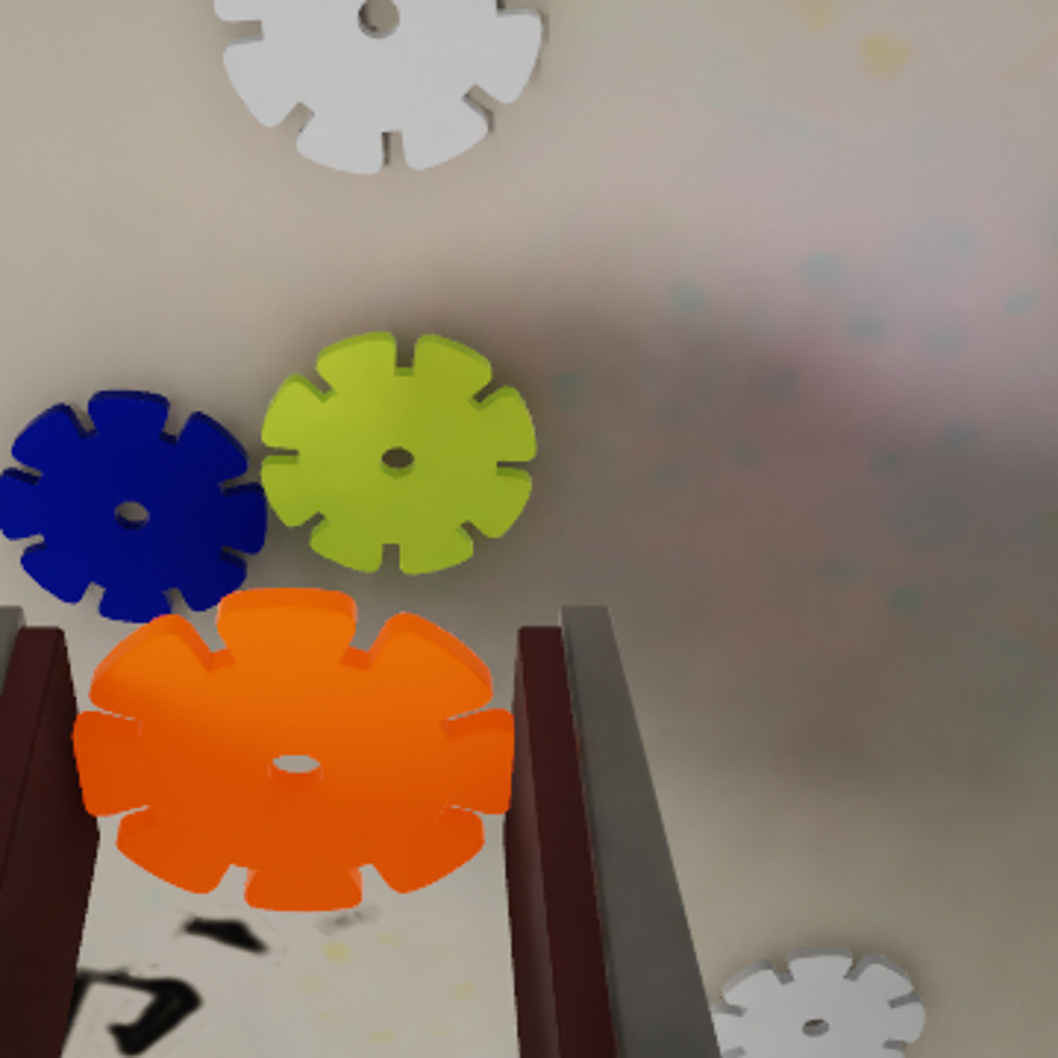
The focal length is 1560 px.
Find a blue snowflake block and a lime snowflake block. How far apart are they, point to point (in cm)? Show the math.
Blue snowflake block: at (154, 556), depth: about 19.6 cm
Lime snowflake block: at (383, 495), depth: about 19.0 cm
Offset across the image: about 3.0 cm
Depth offset = 19.6 - 19.0 = 0.6 cm
Straight-line distance = sqrt(offset across the image^2 + depth offset^2) = sqrt(3.0^2 + 0.6^2) = 3.1 cm
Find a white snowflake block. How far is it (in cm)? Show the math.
Position in the image: (374, 72)
Edges: (235, 86), (525, 86)
Size in the image = 525 - 235 = 290 px
Actual size: about 3.0 cm
Depth = focal length * actual size / size in the image = 1560 * 3.0 / 290 = 16.1 cm
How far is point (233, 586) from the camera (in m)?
0.198
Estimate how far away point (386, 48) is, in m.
0.159
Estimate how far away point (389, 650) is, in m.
0.107
